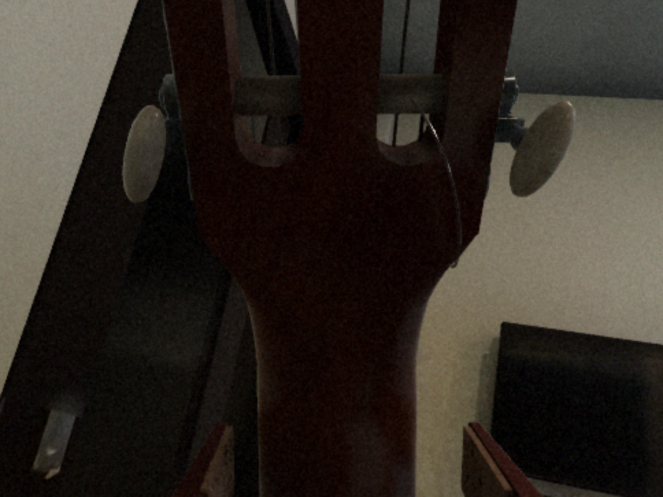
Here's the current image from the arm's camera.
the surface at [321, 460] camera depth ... 0.16m
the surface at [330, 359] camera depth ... 0.15m
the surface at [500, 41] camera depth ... 0.12m
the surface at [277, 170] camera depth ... 0.13m
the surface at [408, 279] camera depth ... 0.14m
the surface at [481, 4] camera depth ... 0.11m
